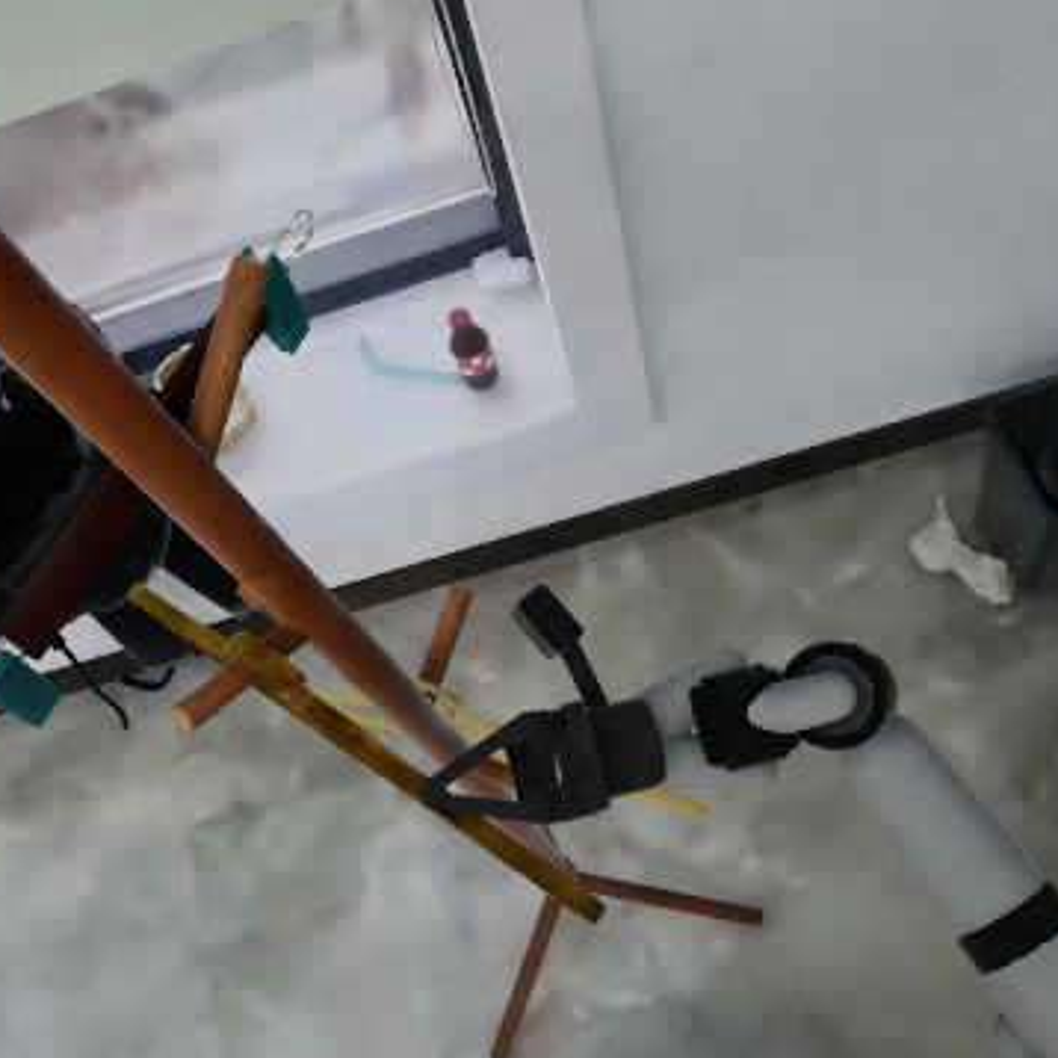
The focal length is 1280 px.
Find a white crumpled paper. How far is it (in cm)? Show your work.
Location: (923, 545)
Edges: (926, 526), (999, 602)
Size in the image = sqrt((999 - 926)**2 + (602 - 526)**2) = 105 px
True size ~ 14.5 cm
Depth = focal length * true size / size in the image = 1280 * 14.5 / 105 = 176.8 cm
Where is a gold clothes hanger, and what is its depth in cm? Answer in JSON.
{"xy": [273, 672], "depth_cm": 70.3}
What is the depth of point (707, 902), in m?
1.66
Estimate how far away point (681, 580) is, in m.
1.91
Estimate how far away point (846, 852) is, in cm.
170.4
